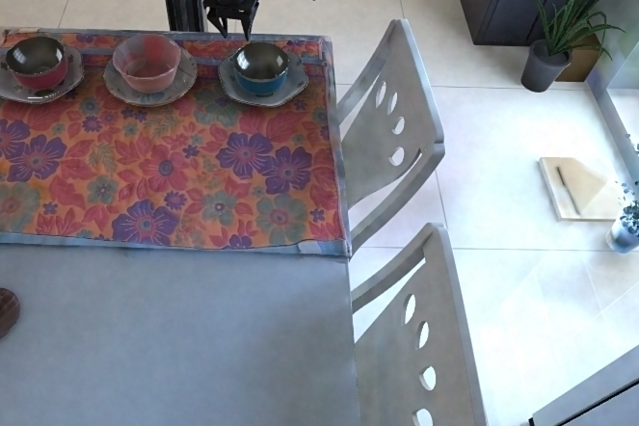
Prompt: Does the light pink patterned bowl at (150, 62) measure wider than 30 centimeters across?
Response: no

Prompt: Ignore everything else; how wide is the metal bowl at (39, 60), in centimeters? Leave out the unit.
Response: 13

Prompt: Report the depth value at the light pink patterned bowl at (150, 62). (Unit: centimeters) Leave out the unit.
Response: 129

